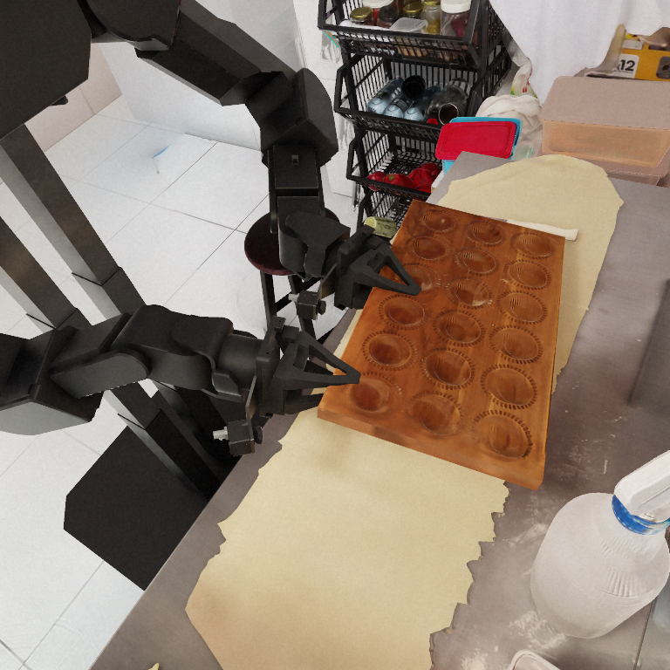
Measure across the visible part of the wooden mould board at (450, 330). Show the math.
Physical span ~ 22.1 cm
Edges: (366, 302), (553, 364)
Span in the image = sqrt((553 - 366)**2 + (364 - 302)**2) = 197 px
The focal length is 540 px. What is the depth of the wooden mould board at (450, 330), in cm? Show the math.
Distance from the camera = focal length * physical span / span in the image = 540 * 22.1 / 197 = 60.6 cm
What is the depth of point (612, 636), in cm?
50.3
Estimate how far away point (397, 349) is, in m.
0.606
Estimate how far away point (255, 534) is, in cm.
61.4
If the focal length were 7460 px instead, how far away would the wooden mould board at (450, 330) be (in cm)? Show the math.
Distance from the camera = focal length * physical span / span in the image = 7460 * 22.1 / 197 = 836.9 cm
